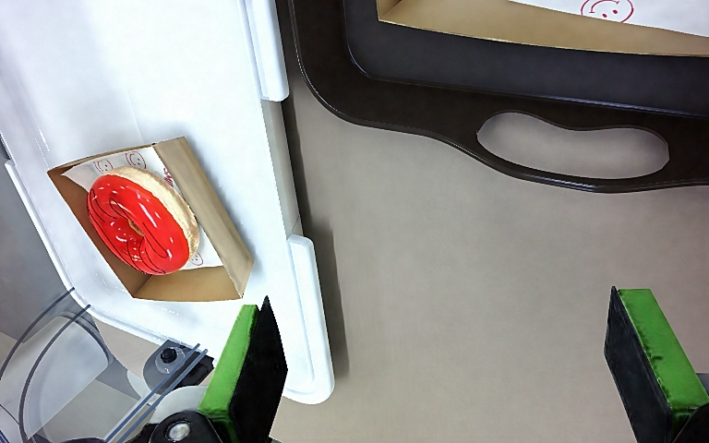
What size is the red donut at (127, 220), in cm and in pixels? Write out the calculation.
True size ≈ 9.0 cm
Edge pixels: (99, 177), (185, 262)
Apparent size = √((185 − 99)² + (262 − 177)²) = 121 px
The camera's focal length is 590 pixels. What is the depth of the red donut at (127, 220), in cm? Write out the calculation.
Depth = focal length × true size ÷ apparent size = 590 × 9.0 ÷ 121 = 43.9 cm
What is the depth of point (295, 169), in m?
0.388
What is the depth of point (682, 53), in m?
0.206
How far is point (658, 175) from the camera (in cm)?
24.3
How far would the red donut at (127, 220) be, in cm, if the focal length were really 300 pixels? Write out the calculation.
Depth = focal length × true size ÷ apparent size = 300 × 9.0 ÷ 121 = 22.3 cm
